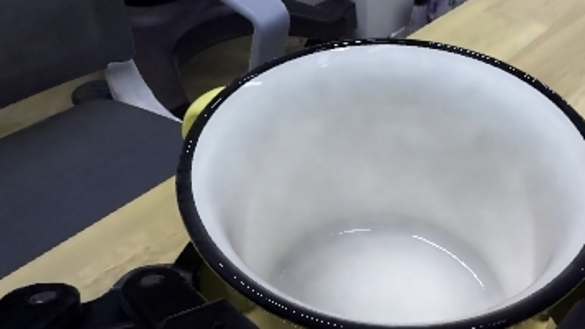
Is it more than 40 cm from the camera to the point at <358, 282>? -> No.
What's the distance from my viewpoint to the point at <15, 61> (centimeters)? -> 66.3 cm.
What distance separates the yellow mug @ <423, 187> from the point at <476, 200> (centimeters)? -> 2.0 cm.
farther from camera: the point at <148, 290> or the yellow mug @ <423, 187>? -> The yellow mug @ <423, 187>.
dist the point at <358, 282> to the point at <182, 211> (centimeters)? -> 9.0 cm.
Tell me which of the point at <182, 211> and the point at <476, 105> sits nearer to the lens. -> The point at <182, 211>.
